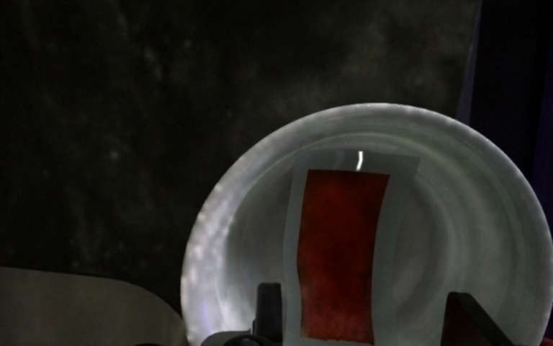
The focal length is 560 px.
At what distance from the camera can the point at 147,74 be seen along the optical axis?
21.0 centimetres

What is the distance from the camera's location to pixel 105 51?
0.207 meters

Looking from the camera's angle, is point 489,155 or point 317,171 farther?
point 317,171

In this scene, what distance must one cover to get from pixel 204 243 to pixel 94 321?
0.789 feet

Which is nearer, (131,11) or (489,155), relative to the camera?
(489,155)

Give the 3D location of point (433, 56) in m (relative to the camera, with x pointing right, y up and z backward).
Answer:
(0.060, 0.044, -0.214)

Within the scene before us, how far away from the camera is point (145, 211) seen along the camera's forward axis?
0.219m

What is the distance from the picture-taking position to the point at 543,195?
13.21 inches

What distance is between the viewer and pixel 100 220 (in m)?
0.219

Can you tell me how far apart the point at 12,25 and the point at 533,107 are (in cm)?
28.4

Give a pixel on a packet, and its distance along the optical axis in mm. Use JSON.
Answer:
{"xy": [333, 295], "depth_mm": 219}

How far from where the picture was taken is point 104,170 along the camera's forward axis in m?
0.215

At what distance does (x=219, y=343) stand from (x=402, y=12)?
0.462 feet

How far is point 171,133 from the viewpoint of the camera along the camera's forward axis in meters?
0.214

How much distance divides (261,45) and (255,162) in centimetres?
6.0

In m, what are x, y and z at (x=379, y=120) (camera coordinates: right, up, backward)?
(0.031, 0.016, -0.169)

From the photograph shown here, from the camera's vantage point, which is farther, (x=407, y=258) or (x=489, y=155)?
(x=407, y=258)

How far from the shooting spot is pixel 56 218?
21.8 cm
